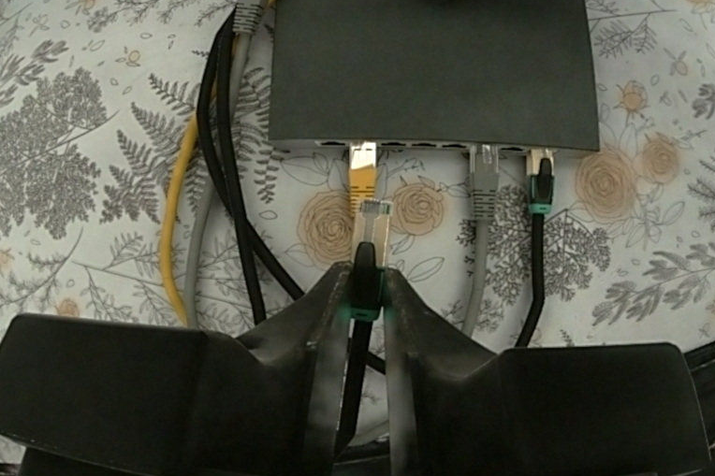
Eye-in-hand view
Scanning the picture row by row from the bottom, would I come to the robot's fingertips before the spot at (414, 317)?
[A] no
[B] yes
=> A
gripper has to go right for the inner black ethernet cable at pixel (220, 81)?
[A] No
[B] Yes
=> A
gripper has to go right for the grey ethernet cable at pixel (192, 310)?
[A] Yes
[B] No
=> B
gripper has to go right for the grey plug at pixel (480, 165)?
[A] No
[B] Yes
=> B
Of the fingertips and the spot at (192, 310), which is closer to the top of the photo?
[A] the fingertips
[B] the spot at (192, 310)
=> A
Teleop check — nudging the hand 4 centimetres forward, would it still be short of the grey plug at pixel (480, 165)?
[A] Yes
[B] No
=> A
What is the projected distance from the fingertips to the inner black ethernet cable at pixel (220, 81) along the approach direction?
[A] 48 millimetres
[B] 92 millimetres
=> B
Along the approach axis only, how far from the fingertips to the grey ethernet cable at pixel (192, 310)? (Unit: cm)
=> 1.8 centimetres
